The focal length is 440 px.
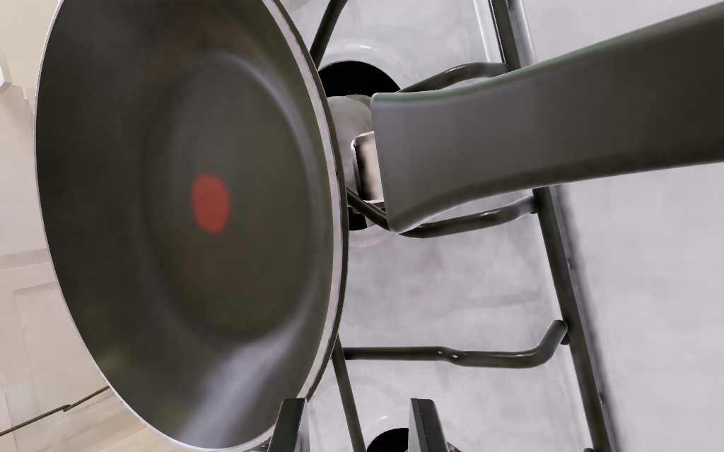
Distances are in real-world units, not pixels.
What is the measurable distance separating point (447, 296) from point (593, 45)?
0.594 feet

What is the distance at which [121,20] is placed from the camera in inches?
9.94

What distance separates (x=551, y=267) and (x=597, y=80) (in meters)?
0.123

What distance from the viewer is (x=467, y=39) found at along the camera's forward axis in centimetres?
21.9

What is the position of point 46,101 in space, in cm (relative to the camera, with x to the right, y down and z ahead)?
(-20.4, -8.1, 28.4)

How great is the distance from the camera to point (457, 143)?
11.0 centimetres

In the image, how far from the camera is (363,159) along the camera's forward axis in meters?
0.159

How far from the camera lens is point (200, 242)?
275mm

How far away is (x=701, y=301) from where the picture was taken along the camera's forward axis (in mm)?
159

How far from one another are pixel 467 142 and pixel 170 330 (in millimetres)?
261

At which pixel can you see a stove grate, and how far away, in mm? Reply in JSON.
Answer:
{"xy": [577, 342], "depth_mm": 184}

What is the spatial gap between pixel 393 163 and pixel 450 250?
0.112 m

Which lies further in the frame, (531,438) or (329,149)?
(531,438)

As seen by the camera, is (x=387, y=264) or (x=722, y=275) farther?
(x=387, y=264)

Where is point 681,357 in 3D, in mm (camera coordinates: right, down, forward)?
(120, 49, 164)

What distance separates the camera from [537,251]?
210 mm

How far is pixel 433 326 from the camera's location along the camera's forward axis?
25.3 centimetres

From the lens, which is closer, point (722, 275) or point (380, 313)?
point (722, 275)
